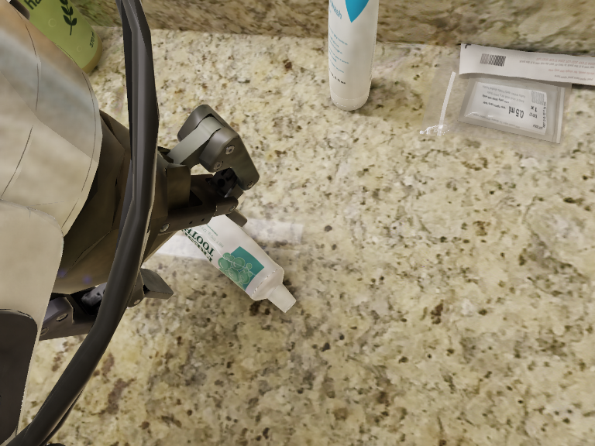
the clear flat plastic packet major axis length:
11.9 centimeters.
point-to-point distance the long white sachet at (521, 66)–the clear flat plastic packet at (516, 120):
5.5 centimeters.
